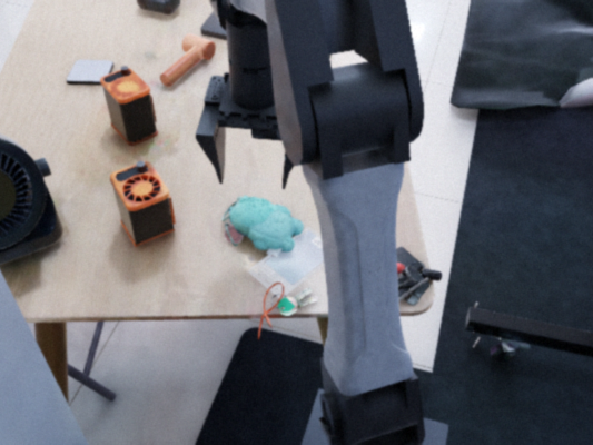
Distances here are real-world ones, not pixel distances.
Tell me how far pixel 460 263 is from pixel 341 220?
1478mm

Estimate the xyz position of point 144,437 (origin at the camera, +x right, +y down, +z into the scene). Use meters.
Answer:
(-0.352, 0.497, 1.524)

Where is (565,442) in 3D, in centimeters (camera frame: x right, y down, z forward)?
(62.5, 51.0, 152.1)

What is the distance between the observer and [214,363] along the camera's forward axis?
165.8cm

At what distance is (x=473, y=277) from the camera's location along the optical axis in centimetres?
184.5

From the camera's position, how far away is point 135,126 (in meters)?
1.04

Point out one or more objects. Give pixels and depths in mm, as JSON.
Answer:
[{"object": "teal plush keychain", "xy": [266, 234], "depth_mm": 894}, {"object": "id badge", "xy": [292, 270], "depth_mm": 891}, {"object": "mini fan", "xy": [154, 217], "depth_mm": 885}]

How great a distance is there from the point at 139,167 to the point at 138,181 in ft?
0.07

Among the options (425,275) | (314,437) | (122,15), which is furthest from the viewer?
(122,15)

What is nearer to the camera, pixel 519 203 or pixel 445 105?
pixel 519 203

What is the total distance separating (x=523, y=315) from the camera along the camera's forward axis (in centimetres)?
176.0

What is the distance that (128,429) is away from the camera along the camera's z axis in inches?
60.49

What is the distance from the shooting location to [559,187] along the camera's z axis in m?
2.10

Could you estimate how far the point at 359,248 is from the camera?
1.585 ft

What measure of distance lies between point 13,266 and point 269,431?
2.733 feet

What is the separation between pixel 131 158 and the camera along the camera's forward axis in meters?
1.04

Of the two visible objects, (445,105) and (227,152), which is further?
(445,105)

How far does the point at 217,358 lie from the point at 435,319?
22.99 inches
